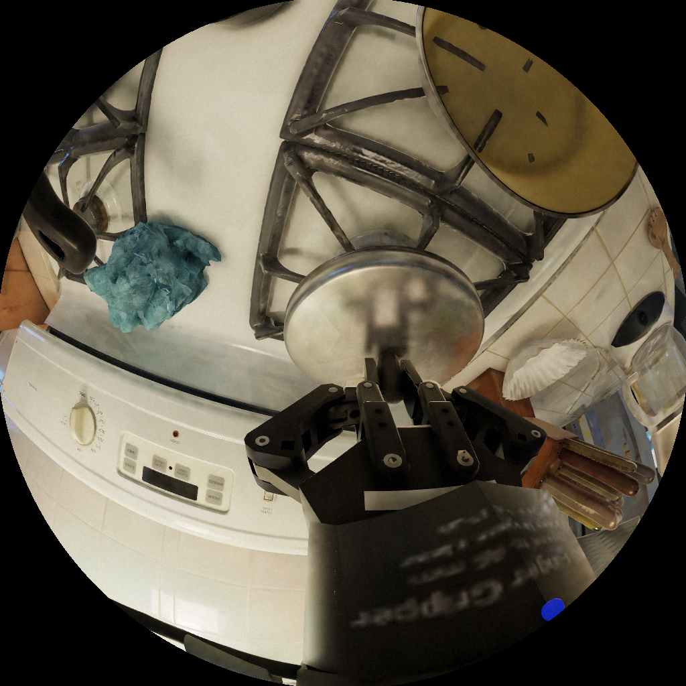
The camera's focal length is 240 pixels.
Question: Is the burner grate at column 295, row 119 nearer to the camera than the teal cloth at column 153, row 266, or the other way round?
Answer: the burner grate

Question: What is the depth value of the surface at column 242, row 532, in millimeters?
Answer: about 185 millimeters

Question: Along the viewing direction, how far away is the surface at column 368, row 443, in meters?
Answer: about 0.080 meters

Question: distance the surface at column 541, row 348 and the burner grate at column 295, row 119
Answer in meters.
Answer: about 0.327 meters

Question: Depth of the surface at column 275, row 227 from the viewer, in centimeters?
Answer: about 18.6 centimeters

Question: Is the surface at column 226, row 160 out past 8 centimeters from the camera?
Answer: yes

